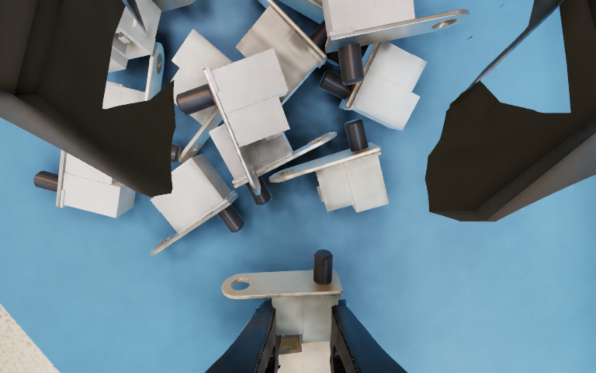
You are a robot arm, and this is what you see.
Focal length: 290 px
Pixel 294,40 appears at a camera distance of 0.086m.
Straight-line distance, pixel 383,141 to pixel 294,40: 0.046m.
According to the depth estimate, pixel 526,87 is 0.101m from the camera.
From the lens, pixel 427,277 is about 0.119m away.
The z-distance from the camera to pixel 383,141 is 0.105m.
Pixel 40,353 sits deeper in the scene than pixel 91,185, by 1.005m.
